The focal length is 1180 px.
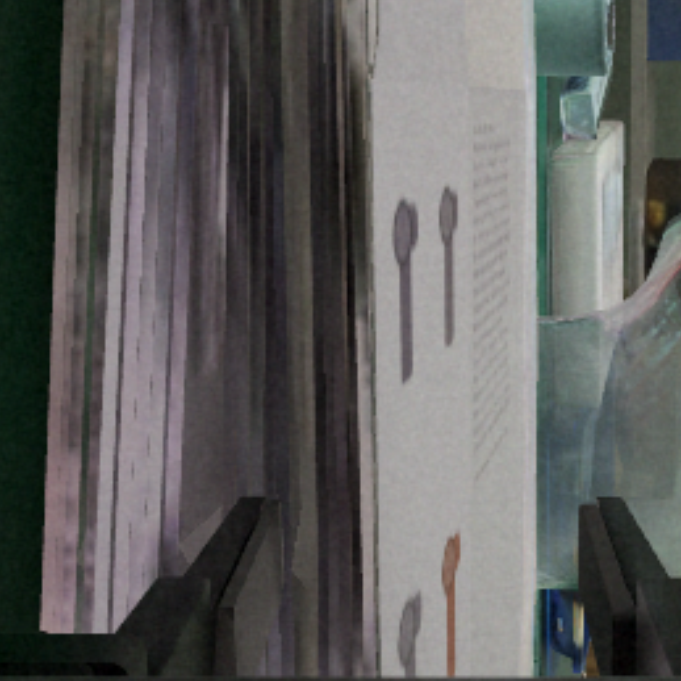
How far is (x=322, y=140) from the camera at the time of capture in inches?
9.47

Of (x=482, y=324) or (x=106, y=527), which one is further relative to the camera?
(x=482, y=324)

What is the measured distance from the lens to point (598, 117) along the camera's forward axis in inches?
35.36

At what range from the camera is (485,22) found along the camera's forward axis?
0.26m

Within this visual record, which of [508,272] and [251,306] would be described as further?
[508,272]

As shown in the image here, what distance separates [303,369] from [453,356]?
0.04 meters

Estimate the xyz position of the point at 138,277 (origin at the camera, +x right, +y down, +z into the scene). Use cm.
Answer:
(-3.9, -1.3, 23.6)

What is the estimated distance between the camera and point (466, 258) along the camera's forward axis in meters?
0.24

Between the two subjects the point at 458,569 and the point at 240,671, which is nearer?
the point at 240,671

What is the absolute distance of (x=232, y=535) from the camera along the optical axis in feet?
0.58

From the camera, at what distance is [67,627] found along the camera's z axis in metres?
0.24

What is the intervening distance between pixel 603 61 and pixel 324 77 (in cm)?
47.1

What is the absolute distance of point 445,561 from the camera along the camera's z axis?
23.5cm

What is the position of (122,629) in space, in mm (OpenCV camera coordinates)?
(-24, 32, 138)

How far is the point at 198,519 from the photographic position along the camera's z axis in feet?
0.81

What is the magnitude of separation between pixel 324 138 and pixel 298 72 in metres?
0.01

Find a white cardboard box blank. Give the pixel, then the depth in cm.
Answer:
[432, 429], 22.0 cm

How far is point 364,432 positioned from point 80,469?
0.06m
